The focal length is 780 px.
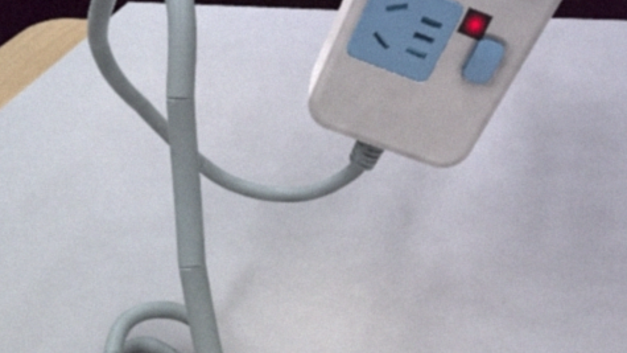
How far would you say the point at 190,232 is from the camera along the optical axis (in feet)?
0.636

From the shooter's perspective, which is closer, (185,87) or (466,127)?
(185,87)

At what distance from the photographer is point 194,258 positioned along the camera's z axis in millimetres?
194

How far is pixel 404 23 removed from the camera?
285mm

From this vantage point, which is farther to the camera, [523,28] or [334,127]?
[334,127]

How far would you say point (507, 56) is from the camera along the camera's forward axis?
0.292m

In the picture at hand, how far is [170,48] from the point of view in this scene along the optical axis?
18.9 centimetres

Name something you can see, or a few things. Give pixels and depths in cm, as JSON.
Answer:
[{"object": "grey power cord", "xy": [201, 310], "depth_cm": 19.5}]

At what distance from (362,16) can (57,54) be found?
0.431 meters

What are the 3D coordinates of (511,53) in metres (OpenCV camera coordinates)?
(0.074, -0.046, 0.292)

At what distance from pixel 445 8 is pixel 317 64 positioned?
0.059 meters

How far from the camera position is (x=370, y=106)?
30.4cm

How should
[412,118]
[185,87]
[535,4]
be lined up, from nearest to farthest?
[185,87]
[535,4]
[412,118]

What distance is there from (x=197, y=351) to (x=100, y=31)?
0.395ft

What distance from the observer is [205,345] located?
0.195 meters

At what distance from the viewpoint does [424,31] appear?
11.29 inches

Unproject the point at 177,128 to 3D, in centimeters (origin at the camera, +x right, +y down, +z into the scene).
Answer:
(-3.3, -1.2, 19.1)
